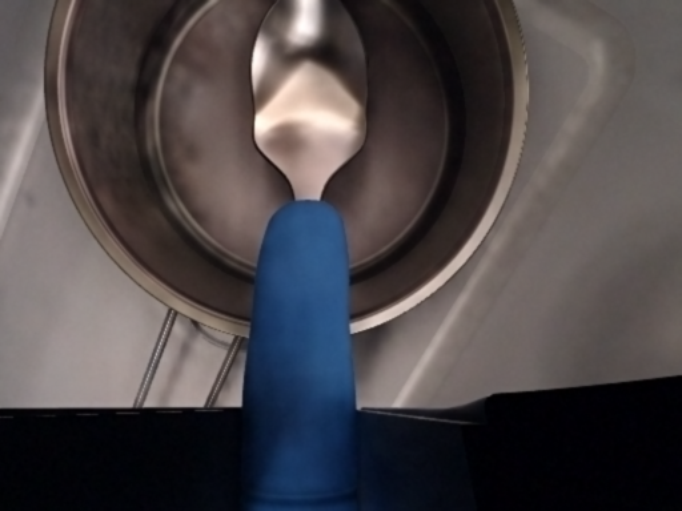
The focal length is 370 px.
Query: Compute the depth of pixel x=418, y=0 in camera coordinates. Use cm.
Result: That's 9.3 cm.
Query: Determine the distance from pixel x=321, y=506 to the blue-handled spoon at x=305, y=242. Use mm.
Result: About 48 mm, straight-line.
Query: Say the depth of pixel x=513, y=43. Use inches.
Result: 2.8 in, roughly.
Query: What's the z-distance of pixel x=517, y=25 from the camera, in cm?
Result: About 7.1 cm.
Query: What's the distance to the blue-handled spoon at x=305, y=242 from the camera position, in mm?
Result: 74 mm from the camera.
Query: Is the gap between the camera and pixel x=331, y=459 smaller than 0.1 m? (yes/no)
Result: Yes.
